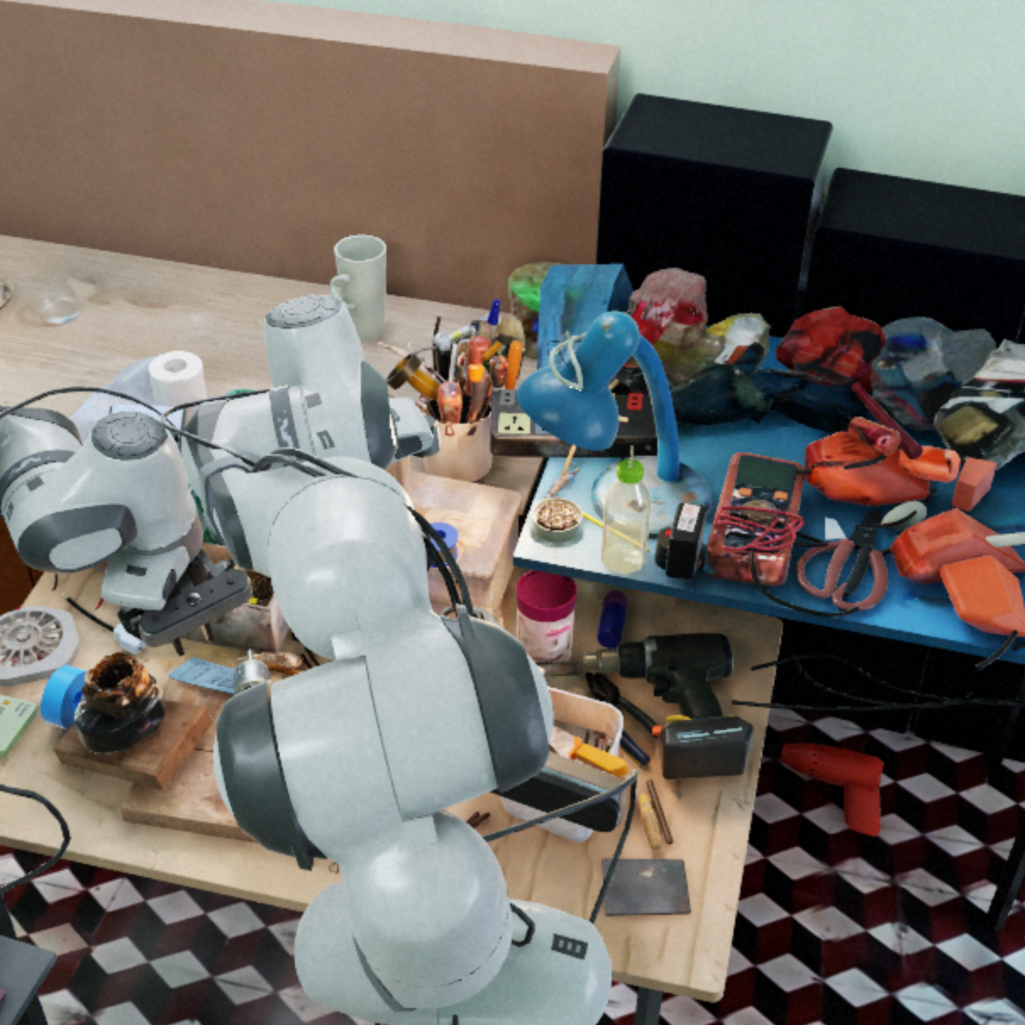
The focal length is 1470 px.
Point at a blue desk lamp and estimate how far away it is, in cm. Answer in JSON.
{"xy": [558, 407], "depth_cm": 166.4}
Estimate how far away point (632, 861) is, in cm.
167.8
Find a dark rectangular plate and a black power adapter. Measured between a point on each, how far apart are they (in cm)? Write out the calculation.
Dark rectangular plate: pixel (632, 893), depth ≈ 164.5 cm
Black power adapter: pixel (680, 544), depth ≈ 172.3 cm
Offset across the image ≈ 39.1 cm
Depth offset = 172.3 − 164.5 = 7.8 cm
Straight-line distance = √(offset across the image² + depth offset²) = √(39.1² + 7.8²) = 39.9 cm
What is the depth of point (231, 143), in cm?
234.7
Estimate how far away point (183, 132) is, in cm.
235.8
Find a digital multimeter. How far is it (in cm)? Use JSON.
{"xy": [763, 495], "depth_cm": 181.1}
